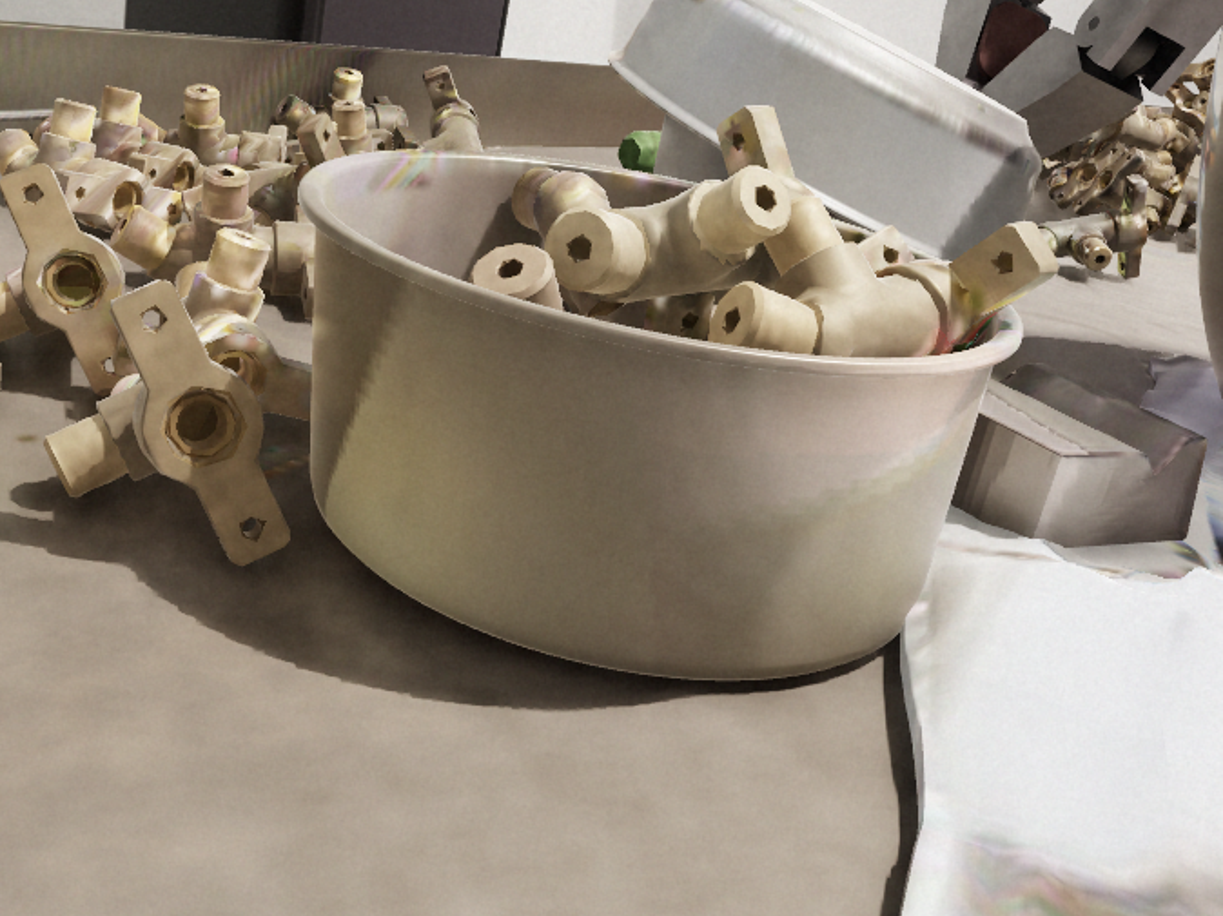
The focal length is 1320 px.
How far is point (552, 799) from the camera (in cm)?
13.7
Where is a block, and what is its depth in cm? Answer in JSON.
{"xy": [1102, 445], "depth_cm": 20.9}
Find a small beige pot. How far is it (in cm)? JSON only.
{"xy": [481, 454], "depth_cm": 15.2}
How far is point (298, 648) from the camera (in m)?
0.154
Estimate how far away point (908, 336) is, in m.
0.167
